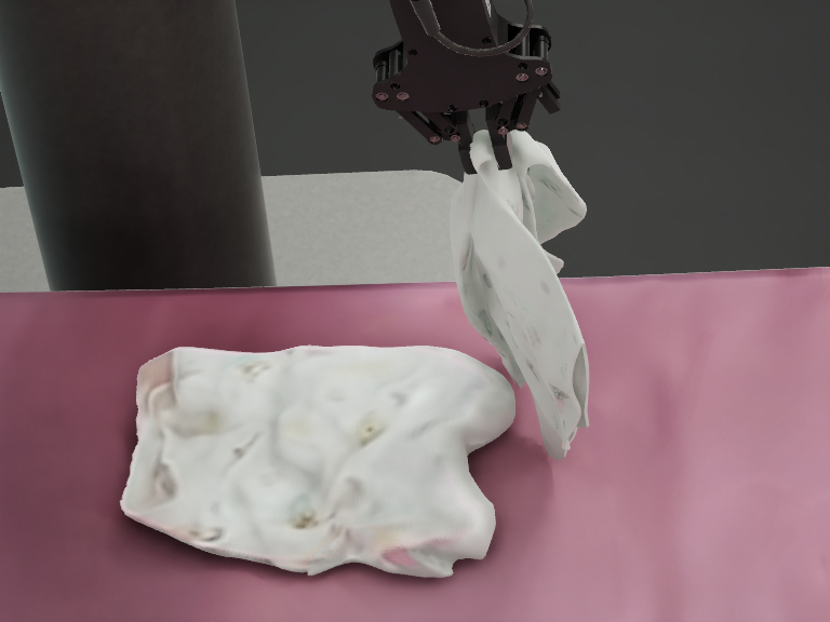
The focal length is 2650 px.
1. what length is the folded printed white cloth at (390, 482)
Answer in metres.
close to 0.20 m
